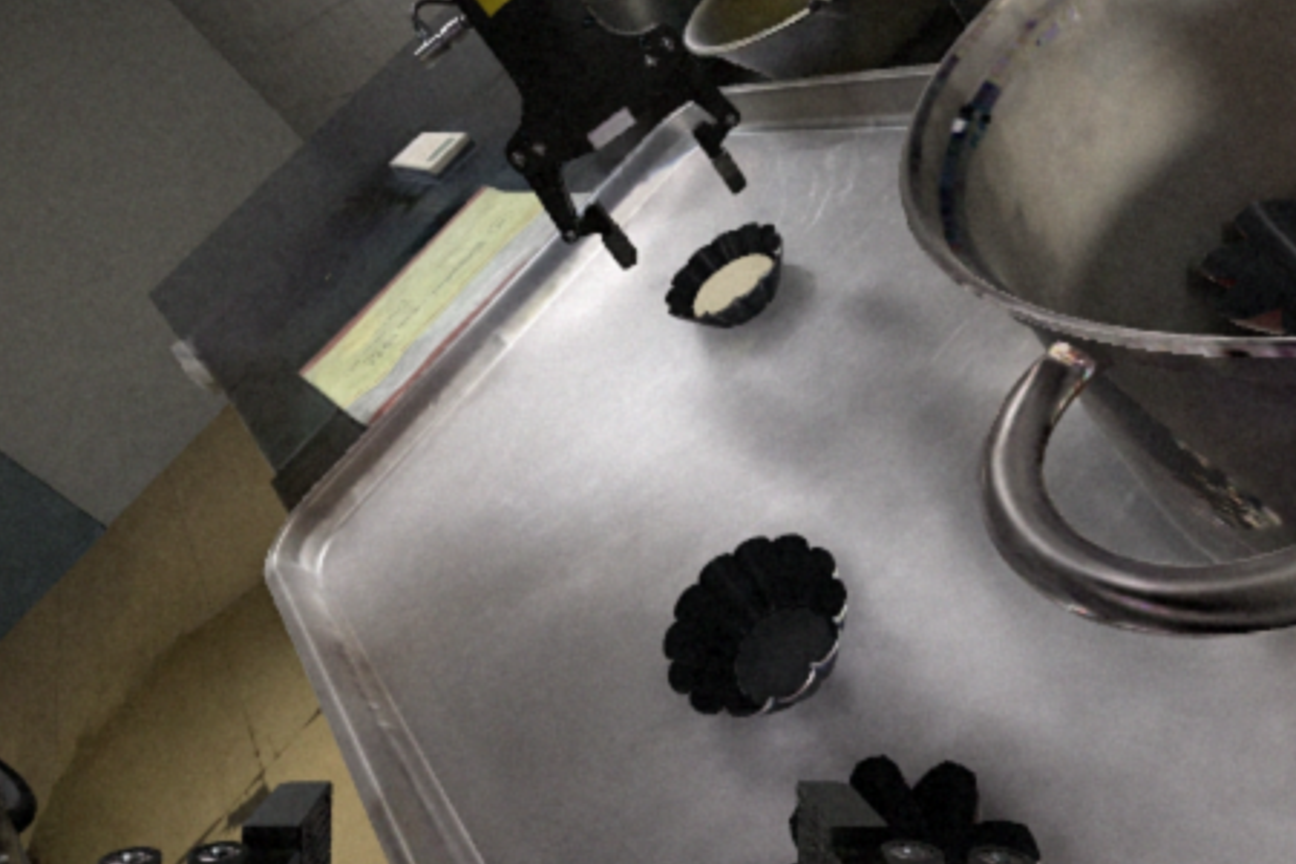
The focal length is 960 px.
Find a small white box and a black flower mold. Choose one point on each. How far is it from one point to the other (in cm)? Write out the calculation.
Small white box: pixel (419, 156), depth: about 107.3 cm
Black flower mold: pixel (750, 246), depth: about 47.9 cm
Gap in the image plane: about 30.3 cm
Depth gap = 107.3 - 47.9 = 59.4 cm
Total distance = sqrt(gap in the image plane^2 + depth gap^2) = sqrt(30.3^2 + 59.4^2) = 66.7 cm
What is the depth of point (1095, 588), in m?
0.15
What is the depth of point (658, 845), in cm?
29.1
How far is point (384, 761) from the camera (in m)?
0.37
